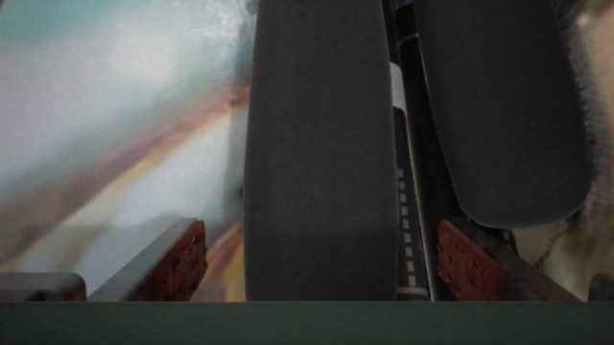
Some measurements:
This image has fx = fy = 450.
Prompt: Along the tool's pointing axis, how far past the tip is the black foam microphone @ column 492, row 131, in centimetres?
Response: 2.4 centimetres

Prompt: For pointing straight at the black foam microphone @ column 492, row 131, is the needed shift up or down in the camera frame?
Response: up

Prompt: What vertical correction in the tool frame aligns the tool tip with the spot at column 155, row 206, in centimetres?
Response: 0.4 centimetres up

Prompt: The gripper tips — how far from the spot at column 369, row 40, in centimetres?
Response: 7.9 centimetres

Prompt: From the wrist camera's point of view, how high or low is the spot at column 423, row 22 relative to the gripper's aim, in centimetres?
Response: 7.7 centimetres up

Prompt: How far is the black foam microphone @ column 492, row 131 laterally from where the fingertips are, in centimetres?
Response: 5.9 centimetres right

